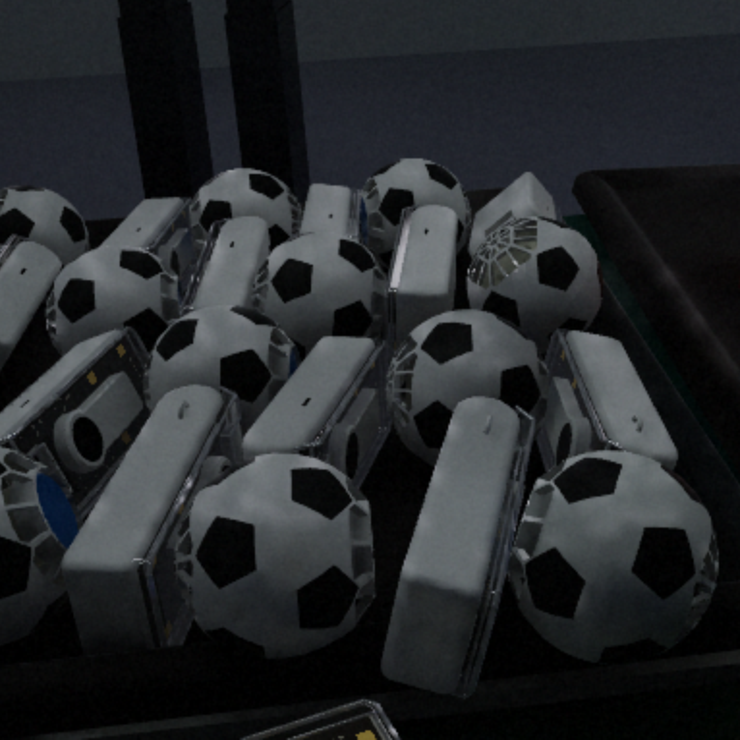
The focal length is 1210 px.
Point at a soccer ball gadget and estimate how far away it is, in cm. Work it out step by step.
Pixel: (267, 570)
Edges: (203, 486), (368, 503)
Apparent span = √((368 − 203)² + (503 − 486)²) = 166 px
Actual span ≈ 5.1 cm
Depth = focal length × actual span ÷ apparent span = 1210 × 5.1 ÷ 166 = 37.2 cm
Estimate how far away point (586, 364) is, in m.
0.457
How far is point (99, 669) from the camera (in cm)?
36.0
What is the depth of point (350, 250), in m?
0.549
